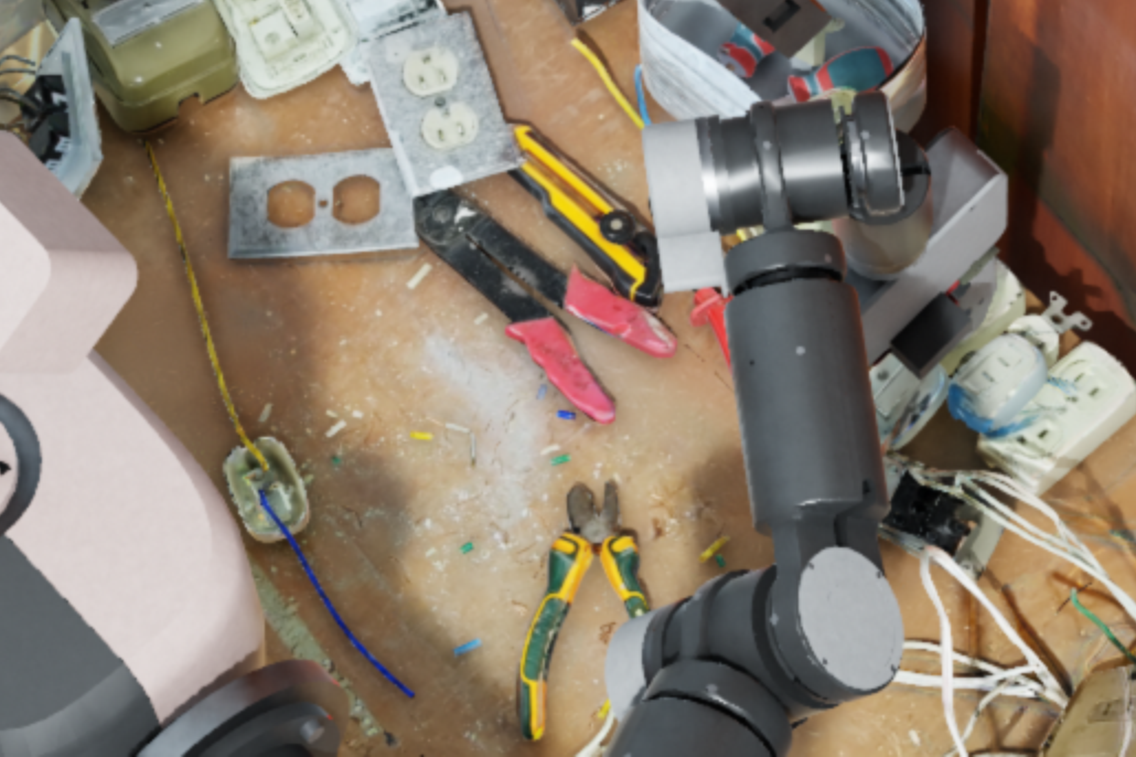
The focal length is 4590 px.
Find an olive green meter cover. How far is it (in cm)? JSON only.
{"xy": [135, 65], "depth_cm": 280.2}
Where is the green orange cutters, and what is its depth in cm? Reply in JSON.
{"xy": [605, 546], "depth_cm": 266.4}
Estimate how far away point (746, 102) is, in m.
2.712
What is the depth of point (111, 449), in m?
2.149
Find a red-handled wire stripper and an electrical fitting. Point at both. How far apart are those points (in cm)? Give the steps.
Red-handled wire stripper: pixel (548, 340), depth ~ 274.1 cm
Electrical fitting: pixel (279, 475), depth ~ 272.3 cm
Difference in the image plane ~ 17.9 cm
Depth difference = 274.1 - 272.3 = 1.8 cm
Total distance = sqrt(difference in the image plane**2 + depth difference**2) = sqrt(17.9**2 + 1.8**2) = 18.0 cm
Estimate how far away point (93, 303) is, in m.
2.021
